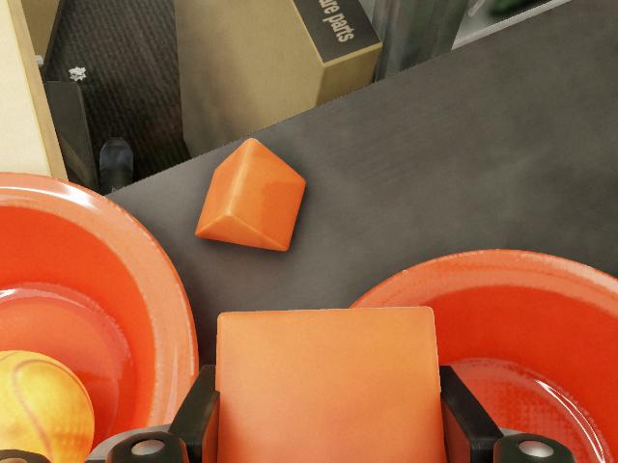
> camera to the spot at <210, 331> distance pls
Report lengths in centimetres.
Maybe 26.0cm.
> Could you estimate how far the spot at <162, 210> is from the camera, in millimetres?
281mm.
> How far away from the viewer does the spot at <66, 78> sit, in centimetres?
117.5cm.
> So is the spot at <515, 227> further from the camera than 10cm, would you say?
yes
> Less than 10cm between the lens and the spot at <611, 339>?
no
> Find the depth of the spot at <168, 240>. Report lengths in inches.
Around 10.9in.
